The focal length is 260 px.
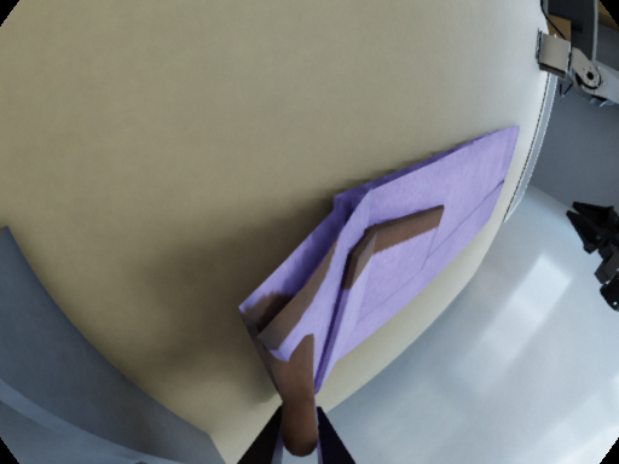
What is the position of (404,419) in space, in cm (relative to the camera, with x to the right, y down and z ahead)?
(20.2, 40.0, 41.6)

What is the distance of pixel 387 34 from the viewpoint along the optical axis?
0.08 meters

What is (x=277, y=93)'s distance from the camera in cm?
6.7

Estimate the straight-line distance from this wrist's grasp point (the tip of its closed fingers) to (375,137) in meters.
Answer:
0.12

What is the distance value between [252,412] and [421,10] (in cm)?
30.3

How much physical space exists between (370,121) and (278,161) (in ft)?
0.14

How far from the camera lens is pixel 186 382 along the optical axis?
0.11 metres

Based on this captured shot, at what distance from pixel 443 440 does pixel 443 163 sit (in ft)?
1.88

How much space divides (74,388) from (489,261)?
43.78 inches

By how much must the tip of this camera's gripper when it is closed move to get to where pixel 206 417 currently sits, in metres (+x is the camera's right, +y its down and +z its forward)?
(-0.073, 0.064, 0.056)

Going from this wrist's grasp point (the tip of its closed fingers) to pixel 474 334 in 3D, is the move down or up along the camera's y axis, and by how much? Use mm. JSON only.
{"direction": "down", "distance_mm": 217}

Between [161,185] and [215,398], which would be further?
[215,398]

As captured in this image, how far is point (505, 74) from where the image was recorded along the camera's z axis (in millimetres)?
166

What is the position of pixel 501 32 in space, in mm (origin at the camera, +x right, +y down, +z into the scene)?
(164, -171, 126)

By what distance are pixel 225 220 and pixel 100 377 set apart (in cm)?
7.5

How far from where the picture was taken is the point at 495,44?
5.05 inches

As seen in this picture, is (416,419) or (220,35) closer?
(220,35)

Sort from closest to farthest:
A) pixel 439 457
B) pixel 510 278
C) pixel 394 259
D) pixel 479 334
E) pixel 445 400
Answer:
pixel 394 259 → pixel 439 457 → pixel 445 400 → pixel 479 334 → pixel 510 278

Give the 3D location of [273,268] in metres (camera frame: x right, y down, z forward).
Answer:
(-0.015, 0.015, 0.106)

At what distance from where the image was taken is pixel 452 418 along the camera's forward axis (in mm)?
401

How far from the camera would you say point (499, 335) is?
0.57 m

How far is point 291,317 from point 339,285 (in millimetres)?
37

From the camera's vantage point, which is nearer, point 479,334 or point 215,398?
point 215,398

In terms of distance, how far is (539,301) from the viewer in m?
0.65

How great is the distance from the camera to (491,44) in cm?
12.5

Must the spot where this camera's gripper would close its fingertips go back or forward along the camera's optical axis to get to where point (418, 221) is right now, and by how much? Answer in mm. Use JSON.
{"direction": "forward", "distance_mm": 44}

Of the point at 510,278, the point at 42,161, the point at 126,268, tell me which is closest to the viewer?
the point at 42,161
